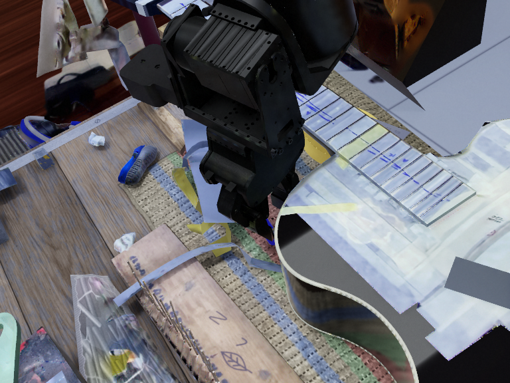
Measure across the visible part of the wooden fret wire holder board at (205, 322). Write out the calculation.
Actual size ≈ 7.3 cm
Endpoints: (174, 350), (232, 299)
Size in the image = sqrt((232 - 174)^2 + (350 - 299)^2) = 77 px
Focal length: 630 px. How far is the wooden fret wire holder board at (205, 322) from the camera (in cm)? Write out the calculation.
Distance = focal length * actual size / size in the image = 630 * 7.3 / 77 = 59.7 cm
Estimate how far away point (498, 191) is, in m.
0.556
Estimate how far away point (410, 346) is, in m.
0.481
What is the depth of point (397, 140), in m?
0.605
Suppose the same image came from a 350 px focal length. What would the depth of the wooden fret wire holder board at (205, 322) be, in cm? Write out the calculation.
Distance = focal length * actual size / size in the image = 350 * 7.3 / 77 = 33.2 cm
